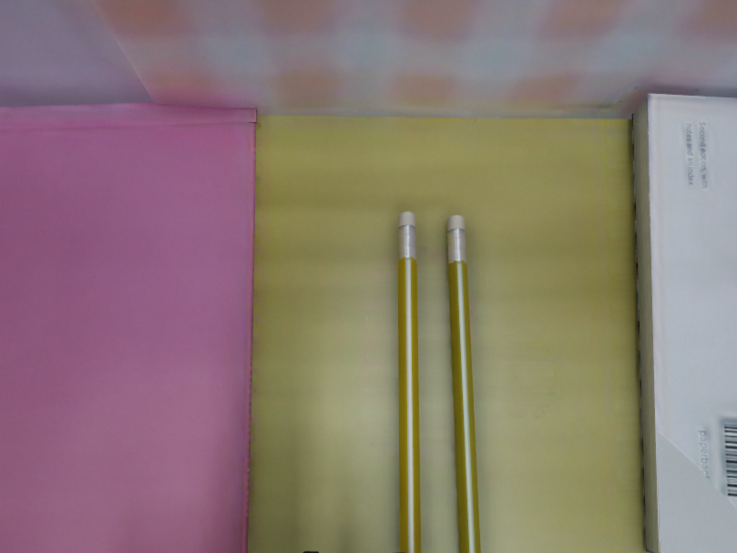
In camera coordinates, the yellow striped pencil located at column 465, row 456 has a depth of twenty-one centimetres.
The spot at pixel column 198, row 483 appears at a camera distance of twenty-one centimetres.
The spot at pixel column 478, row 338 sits twenty-three centimetres from the camera.
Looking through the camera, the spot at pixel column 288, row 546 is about twenty-one centimetres away.
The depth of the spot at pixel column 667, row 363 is twenty-one centimetres.
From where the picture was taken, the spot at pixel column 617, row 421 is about twenty-two centimetres away.
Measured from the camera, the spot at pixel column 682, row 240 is twenty-two centimetres away.
